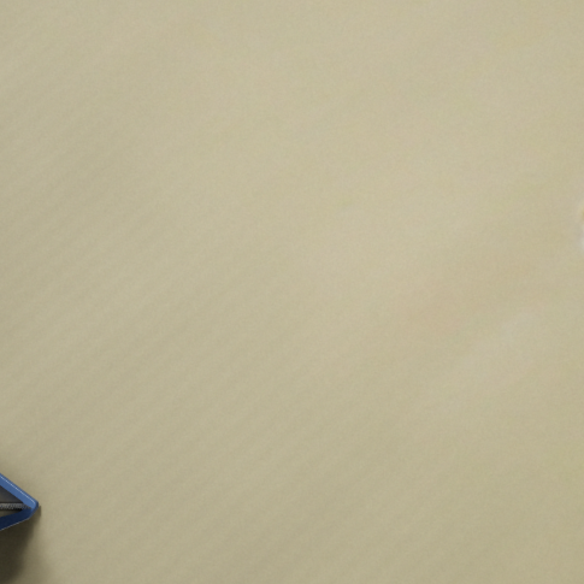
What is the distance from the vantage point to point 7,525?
11.38 inches

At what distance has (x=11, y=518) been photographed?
289 millimetres

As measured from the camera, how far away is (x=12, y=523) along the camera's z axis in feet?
0.948

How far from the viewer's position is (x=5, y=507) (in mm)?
267

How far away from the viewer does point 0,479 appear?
293mm

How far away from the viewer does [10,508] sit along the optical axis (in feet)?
0.913

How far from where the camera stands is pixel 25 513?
0.950 ft

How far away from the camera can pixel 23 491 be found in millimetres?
292

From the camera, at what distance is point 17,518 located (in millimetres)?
289
